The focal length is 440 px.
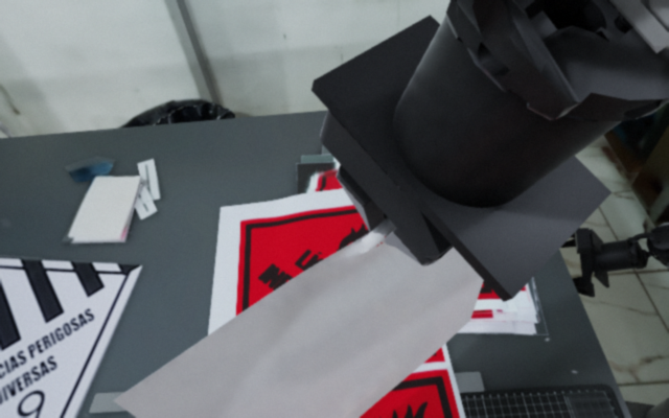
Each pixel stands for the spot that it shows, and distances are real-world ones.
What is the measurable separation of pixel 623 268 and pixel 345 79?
2.934 ft

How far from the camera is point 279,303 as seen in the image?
25.4 cm

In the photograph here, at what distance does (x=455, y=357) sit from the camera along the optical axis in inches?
23.58

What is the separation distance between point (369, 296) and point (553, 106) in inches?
9.33

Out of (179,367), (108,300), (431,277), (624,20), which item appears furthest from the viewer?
(108,300)

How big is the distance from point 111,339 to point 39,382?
106mm

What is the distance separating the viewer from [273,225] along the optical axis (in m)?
0.775

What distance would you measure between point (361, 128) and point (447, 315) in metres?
0.375

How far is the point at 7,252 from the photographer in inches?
31.27

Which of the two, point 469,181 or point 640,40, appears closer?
point 640,40

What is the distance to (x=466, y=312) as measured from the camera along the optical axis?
535 mm

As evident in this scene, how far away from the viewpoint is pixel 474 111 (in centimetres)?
11.6

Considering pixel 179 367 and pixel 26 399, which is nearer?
pixel 179 367

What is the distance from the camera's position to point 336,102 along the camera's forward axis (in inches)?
6.25

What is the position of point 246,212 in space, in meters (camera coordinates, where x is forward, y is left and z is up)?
(0.800, 0.161, -0.007)

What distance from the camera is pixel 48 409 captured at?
60.2cm

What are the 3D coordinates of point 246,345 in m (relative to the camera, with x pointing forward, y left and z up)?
(0.254, 0.051, -0.079)
